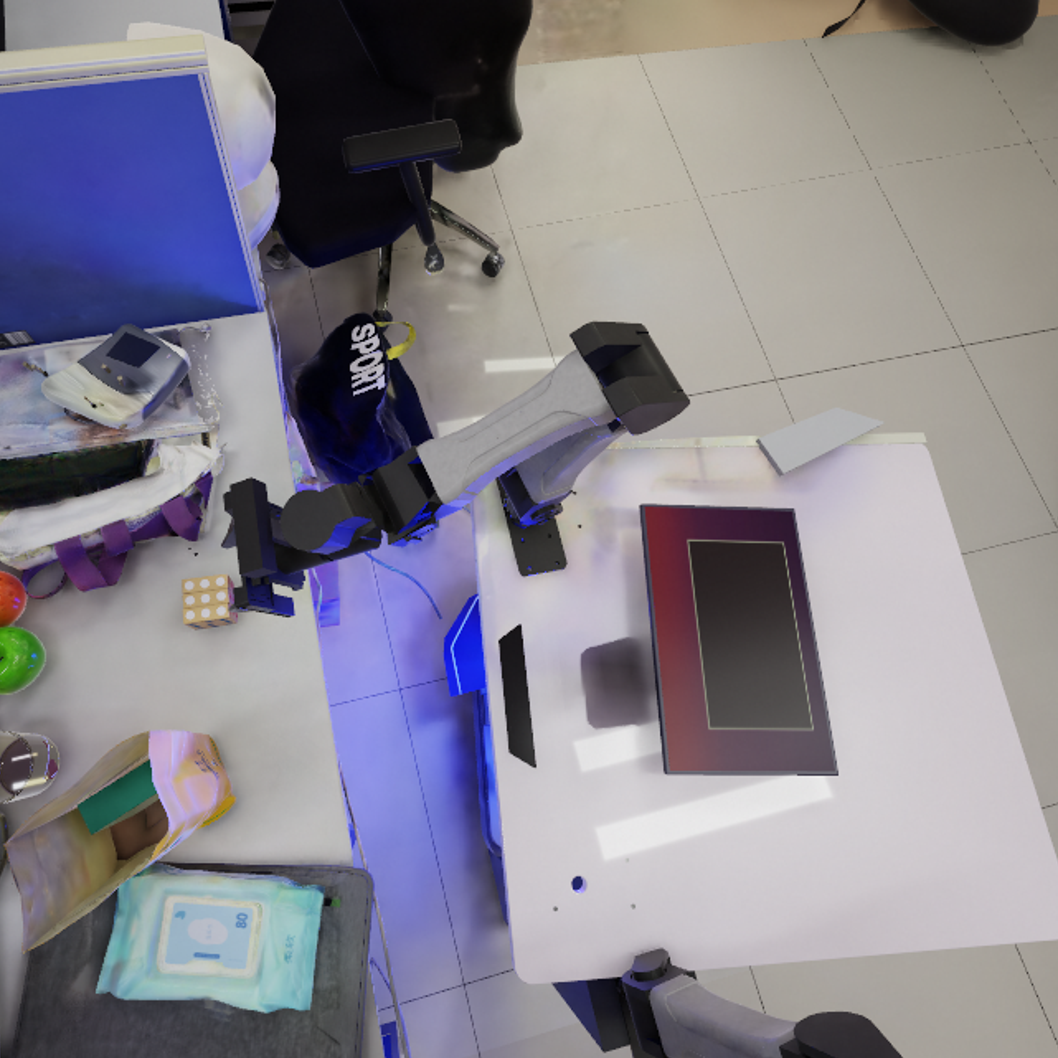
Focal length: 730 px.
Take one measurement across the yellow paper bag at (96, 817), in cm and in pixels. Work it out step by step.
True size ≈ 9.9 cm
Edges: (72, 784), (136, 873)
Size in pixels = √((136 - 72)² + (873 - 784)²) = 110 px
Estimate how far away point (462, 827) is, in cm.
159.2
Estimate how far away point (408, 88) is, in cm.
161.4
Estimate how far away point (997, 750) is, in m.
0.990
